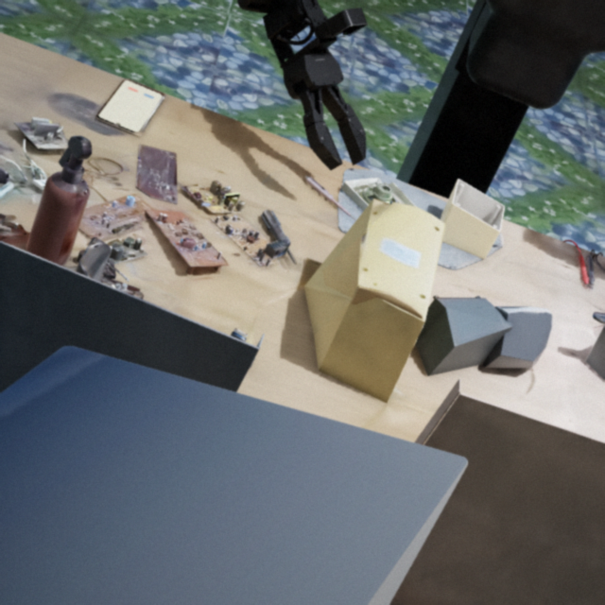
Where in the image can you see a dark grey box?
(461,328)

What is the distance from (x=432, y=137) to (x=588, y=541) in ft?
4.421

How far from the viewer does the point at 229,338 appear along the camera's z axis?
59.01 inches

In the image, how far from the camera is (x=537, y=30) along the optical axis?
2520 millimetres

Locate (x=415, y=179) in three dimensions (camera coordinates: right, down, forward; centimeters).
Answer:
(22.0, -24.1, 292.3)

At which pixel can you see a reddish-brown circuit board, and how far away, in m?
(180, 232), 2.227 m

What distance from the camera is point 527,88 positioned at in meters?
2.598

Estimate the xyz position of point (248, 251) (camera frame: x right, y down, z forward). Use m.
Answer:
(-0.082, -0.077, 2.267)

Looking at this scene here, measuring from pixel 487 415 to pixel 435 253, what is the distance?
2.102 feet

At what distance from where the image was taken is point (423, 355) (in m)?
2.201

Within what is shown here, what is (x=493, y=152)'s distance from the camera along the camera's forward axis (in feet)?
9.428

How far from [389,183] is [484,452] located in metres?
1.052

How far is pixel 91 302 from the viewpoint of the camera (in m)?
1.504

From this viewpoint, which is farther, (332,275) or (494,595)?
(332,275)

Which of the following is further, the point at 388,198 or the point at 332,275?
the point at 388,198

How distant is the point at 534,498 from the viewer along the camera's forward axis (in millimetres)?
1616

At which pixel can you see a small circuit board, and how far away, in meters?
(215,198), 2.353 meters

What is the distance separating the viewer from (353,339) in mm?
2052

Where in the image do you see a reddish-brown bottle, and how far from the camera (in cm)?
(58,231), 203.1 cm

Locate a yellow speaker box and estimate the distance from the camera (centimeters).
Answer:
(380,306), 201.3 centimeters

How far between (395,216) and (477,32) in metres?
0.585

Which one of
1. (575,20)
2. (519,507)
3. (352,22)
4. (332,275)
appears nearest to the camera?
(519,507)

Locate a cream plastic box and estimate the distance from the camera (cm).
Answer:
[455, 215], 245.7 cm
